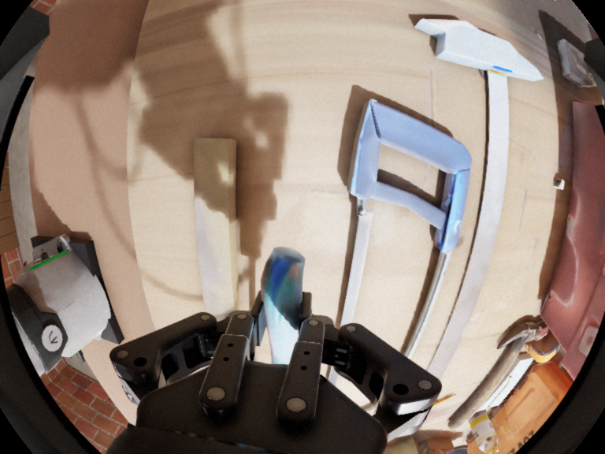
**please estimate depth for the point at 164,146**
approximately 20.5 centimeters

**Range to the long tan bar @ 210,176?**
approximately 19.1 centimeters

**What distance is the hacksaw @ 401,128 from the camera at?**
approximately 17.1 centimeters

**is the point at 358,378 behind the point at 143,27 depth-wise**
nope

**Guess how far the point at 120,108 is from the lens.**
approximately 20.4 centimeters

**Distance of the point at 421,247 from the lens?**
approximately 22.2 centimeters

**Need depth of the point at 201,132 from the camera.**
approximately 20.1 centimeters

